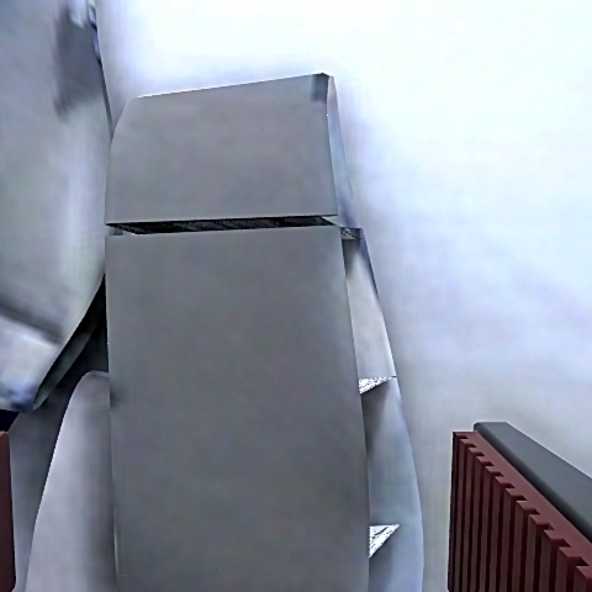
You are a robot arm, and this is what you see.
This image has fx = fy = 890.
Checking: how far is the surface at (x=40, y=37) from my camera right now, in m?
0.14 m

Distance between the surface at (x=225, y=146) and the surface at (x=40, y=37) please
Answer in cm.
4 cm

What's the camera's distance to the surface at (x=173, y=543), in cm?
12 cm

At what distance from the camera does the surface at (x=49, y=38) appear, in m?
0.14 m

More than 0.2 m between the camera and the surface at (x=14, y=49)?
no

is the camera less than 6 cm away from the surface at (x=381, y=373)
no

